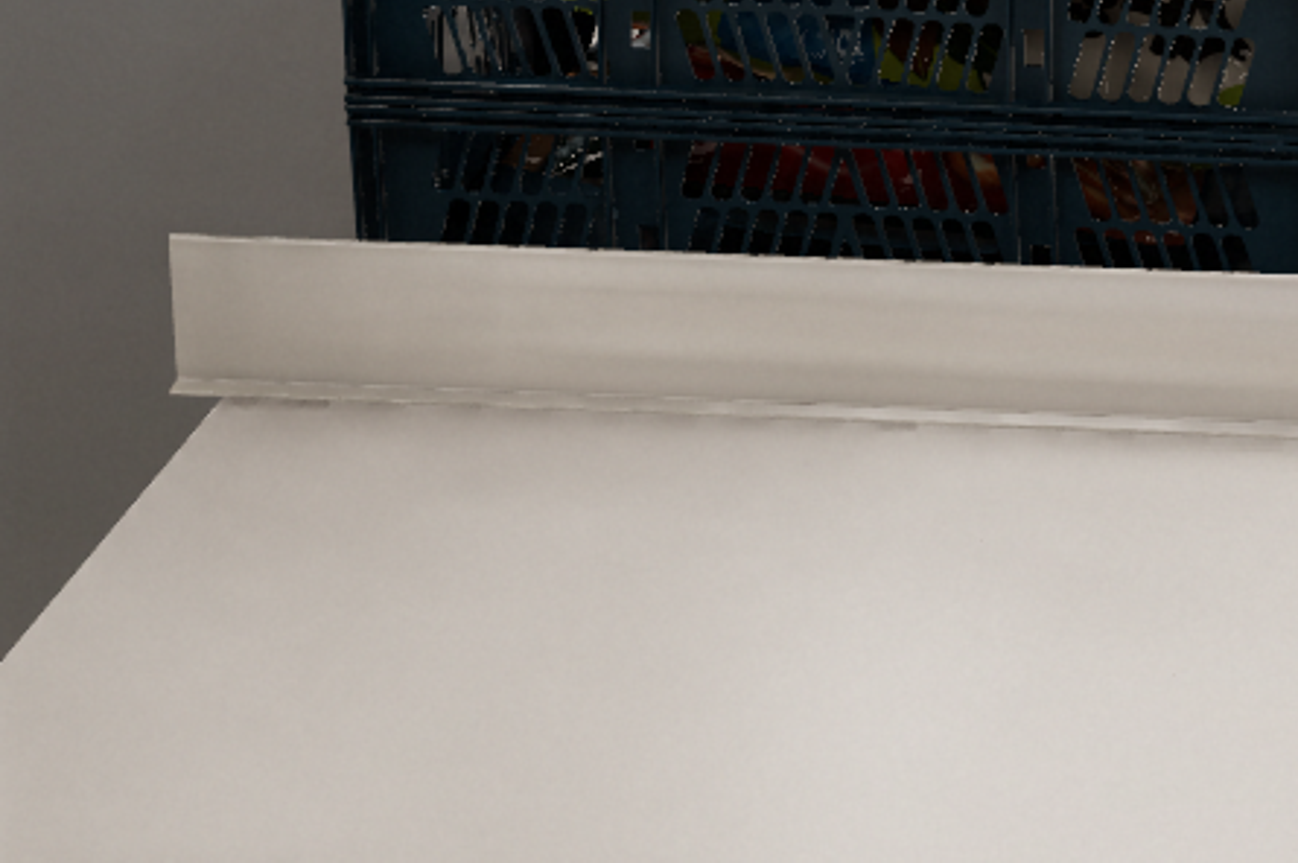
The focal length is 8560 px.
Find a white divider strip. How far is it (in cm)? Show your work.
Location: (727, 348)
Edge pixels: (1201, 434), (1208, 271)
Size in pixels = sqrt((1208 - 1201)^2 + (434 - 271)^2) = 163 px
True size: about 4.7 cm
Distance from the camera = focal length * true size / size in pixels = 8560 * 4.7 / 163 = 246.8 cm
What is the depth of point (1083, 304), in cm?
241.0
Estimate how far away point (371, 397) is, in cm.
244.7
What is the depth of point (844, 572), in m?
2.319
